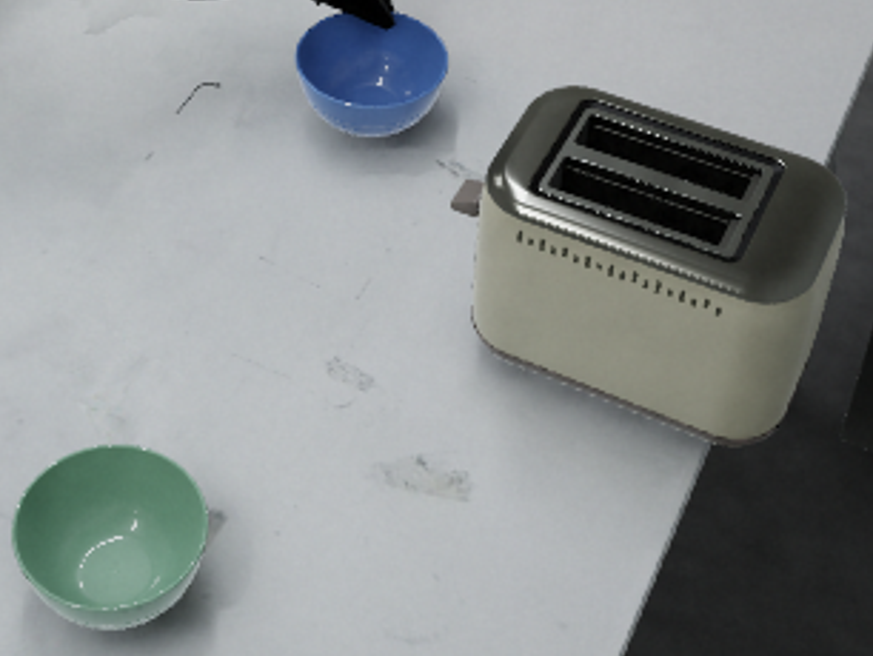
How wide is the green bowl at (135, 554) from the gripper's point of view, in metres? 0.13 m
How wide is the blue bowl at (343, 61) from the gripper's point of view, in metres? 0.13 m
Is the blue bowl at (343, 61) nearer the camera than the green bowl at (135, 554), or is it the reverse? The green bowl
